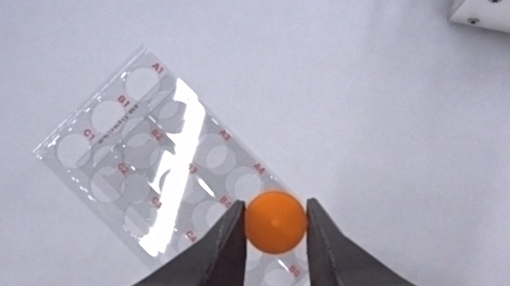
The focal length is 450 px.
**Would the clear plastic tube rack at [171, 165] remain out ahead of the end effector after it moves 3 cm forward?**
Yes.

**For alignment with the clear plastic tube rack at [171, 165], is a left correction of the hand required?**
Yes.

